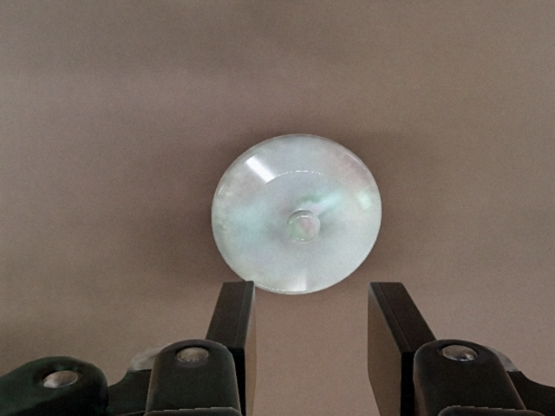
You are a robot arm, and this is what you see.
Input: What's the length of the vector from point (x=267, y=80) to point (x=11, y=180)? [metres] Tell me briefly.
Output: I get 0.095 meters.
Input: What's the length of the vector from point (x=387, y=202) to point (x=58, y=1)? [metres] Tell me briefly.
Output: I get 0.129 meters.
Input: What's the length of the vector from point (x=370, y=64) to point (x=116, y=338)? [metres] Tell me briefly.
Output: I get 0.134 meters.
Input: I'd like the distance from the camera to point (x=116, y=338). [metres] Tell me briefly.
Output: Roughly 0.237 meters.
